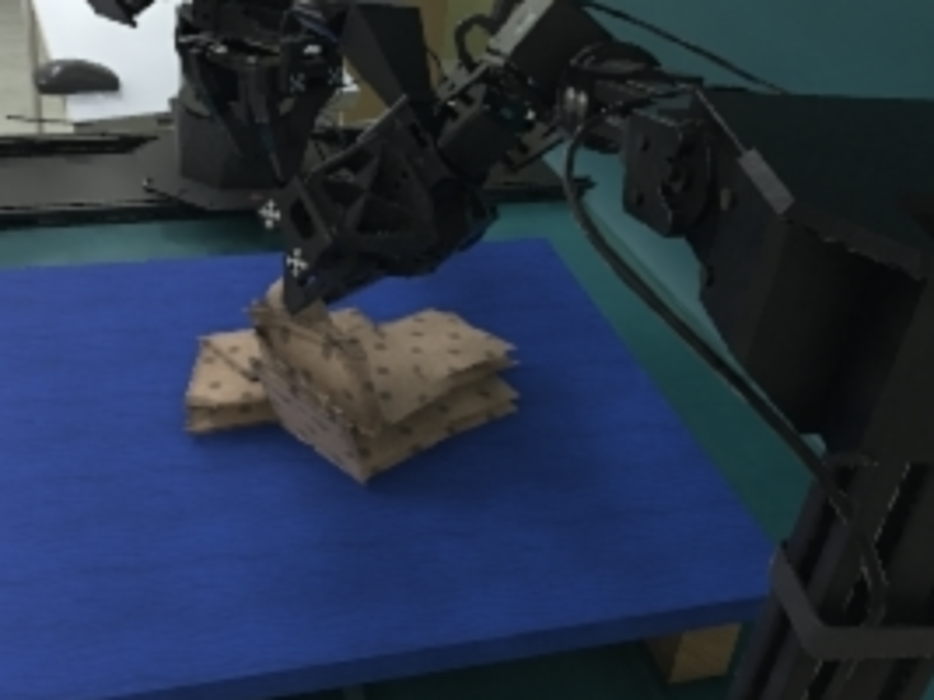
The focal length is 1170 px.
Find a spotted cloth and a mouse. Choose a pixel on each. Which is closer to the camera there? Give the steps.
Spotted cloth: pixel (330, 383), depth: about 70.7 cm
Mouse: pixel (85, 78), depth: about 147.5 cm
Depths: 70.7 < 147.5
Closer: spotted cloth
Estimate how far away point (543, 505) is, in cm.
73.1
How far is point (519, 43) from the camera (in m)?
0.473
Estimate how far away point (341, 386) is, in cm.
69.9
